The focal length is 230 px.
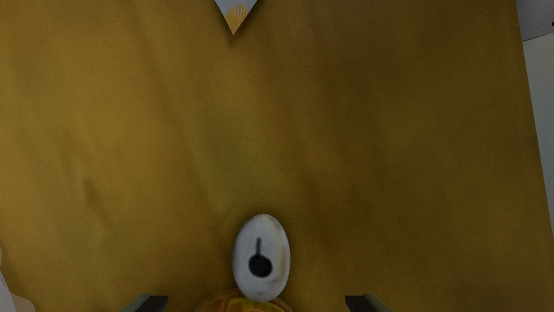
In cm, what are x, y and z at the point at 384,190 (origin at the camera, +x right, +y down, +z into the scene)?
(6.9, 2.2, 15.2)

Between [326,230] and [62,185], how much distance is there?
0.172 metres

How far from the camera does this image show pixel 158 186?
0.142 meters

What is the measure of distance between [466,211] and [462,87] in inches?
3.13

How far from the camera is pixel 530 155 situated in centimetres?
15.4

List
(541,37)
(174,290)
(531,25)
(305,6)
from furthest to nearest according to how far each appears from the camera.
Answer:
(541,37), (531,25), (174,290), (305,6)

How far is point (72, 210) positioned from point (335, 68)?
0.620ft

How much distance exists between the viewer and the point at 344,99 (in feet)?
0.466

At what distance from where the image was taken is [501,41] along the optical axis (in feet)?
0.469

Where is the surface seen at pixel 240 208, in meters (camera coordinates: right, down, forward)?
(-0.024, 0.034, 0.148)

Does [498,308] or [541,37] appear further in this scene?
[541,37]

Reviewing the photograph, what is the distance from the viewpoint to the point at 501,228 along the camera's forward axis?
161 millimetres

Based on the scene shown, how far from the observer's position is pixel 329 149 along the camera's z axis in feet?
0.478

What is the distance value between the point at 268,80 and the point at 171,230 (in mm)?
114

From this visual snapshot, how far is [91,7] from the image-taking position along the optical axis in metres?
0.125

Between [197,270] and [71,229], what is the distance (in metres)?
0.087

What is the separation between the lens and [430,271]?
0.162m

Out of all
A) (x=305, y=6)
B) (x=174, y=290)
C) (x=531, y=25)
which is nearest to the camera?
(x=305, y=6)

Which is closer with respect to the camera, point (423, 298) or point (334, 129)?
point (334, 129)

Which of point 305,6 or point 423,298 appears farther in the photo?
point 423,298

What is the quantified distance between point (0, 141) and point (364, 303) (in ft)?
0.721

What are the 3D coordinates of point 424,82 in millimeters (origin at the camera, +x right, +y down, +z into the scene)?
(88, -45, 143)

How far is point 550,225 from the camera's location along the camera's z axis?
0.162 meters
